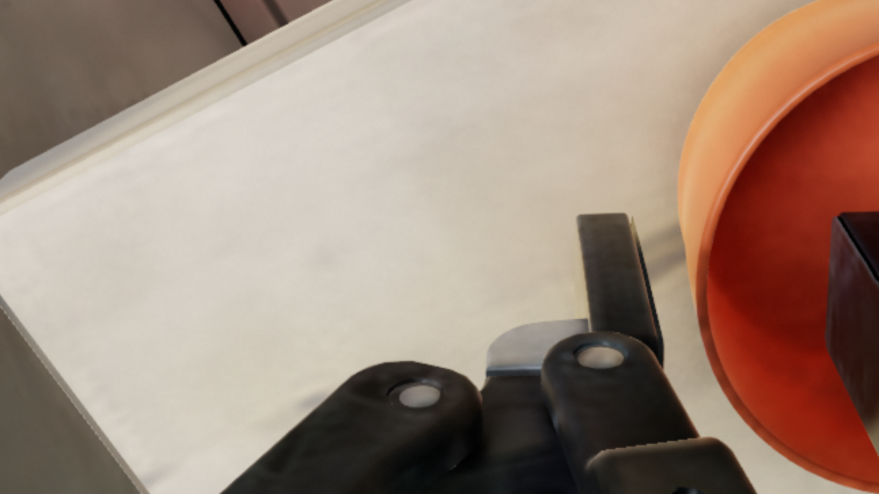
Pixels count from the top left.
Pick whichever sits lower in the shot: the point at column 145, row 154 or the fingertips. The fingertips.
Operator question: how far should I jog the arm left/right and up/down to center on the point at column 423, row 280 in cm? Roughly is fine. 5 to the left, then 2 down
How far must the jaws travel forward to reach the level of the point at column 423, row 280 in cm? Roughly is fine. 5
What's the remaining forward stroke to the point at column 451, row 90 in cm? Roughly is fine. 5
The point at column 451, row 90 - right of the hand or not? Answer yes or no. No.
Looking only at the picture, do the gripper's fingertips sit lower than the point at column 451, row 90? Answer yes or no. Yes.
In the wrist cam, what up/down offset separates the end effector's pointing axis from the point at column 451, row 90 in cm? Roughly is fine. 1 up
